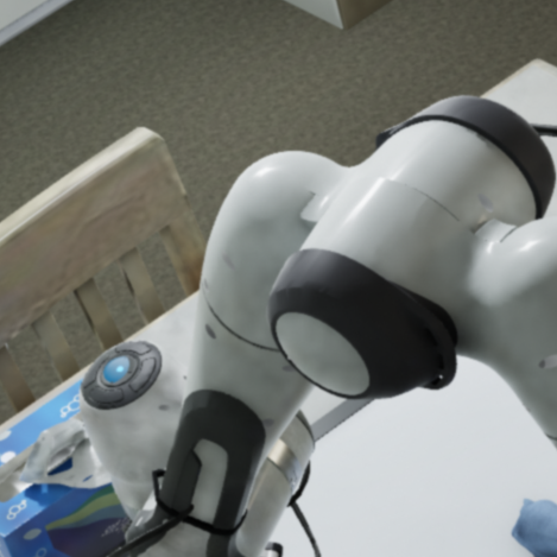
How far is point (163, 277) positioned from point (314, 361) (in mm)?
2312

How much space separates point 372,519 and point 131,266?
0.50m

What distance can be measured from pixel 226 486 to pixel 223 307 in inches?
6.03

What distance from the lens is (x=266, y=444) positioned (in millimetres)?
1579

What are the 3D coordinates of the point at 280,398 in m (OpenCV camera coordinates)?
(0.002, 0.082, 1.553)

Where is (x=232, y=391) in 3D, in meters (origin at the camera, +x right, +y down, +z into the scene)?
(-0.031, 0.077, 1.552)

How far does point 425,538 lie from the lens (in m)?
2.05

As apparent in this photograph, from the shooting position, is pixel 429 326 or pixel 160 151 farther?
pixel 160 151

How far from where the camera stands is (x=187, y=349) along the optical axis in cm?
234.5

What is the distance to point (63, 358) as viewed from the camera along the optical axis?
241.5cm

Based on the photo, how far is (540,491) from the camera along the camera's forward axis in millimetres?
2064

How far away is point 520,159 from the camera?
4.633 feet

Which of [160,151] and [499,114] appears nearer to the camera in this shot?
[499,114]

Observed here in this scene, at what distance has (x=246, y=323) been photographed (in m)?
1.50

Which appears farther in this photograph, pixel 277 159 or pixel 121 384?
pixel 121 384

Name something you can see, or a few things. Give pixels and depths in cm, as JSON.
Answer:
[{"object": "white tissue", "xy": [38, 467], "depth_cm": 207.6}, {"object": "chair", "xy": [112, 189], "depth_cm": 240.5}]

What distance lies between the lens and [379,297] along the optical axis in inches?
52.80

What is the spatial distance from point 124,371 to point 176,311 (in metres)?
0.65
